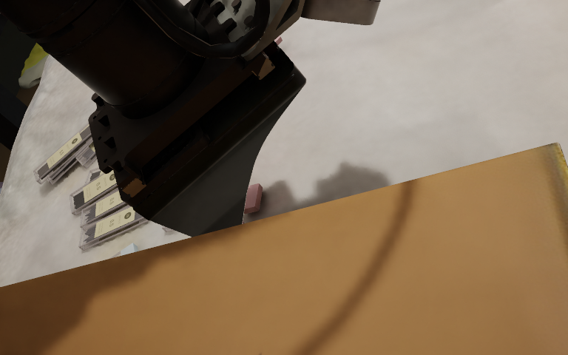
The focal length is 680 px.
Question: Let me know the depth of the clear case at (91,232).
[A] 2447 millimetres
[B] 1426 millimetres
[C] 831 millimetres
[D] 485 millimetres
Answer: [D]

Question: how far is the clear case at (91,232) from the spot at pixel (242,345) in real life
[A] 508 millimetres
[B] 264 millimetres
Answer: [B]

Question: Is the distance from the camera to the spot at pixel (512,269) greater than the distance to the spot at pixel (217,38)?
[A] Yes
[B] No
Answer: [B]

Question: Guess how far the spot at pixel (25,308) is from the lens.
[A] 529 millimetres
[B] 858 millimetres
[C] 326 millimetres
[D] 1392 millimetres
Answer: [C]

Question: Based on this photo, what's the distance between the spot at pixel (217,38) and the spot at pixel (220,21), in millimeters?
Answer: 17 millimetres

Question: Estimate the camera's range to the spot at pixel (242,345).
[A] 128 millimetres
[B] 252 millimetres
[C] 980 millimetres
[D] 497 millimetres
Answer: [B]

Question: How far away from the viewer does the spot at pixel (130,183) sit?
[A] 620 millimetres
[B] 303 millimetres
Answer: [B]

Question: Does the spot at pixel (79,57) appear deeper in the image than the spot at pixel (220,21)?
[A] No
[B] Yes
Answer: [A]

